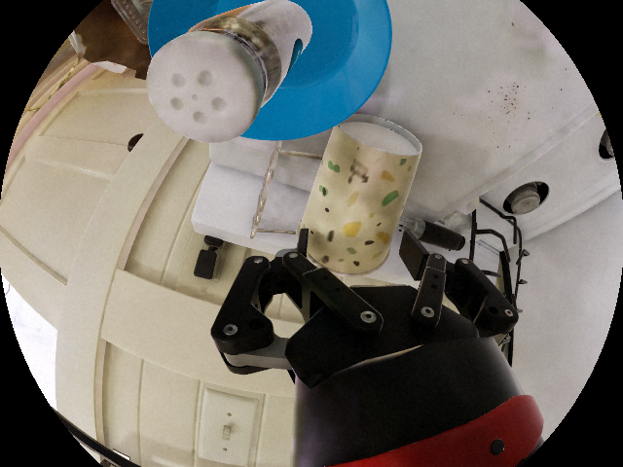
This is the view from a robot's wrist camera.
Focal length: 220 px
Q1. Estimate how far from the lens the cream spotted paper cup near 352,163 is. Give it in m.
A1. Approximately 0.115 m.

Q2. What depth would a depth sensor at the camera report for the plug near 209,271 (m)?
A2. Approximately 0.229 m.

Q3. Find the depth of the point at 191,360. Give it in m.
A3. Approximately 0.191 m.

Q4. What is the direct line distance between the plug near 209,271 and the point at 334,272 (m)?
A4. Approximately 0.149 m.

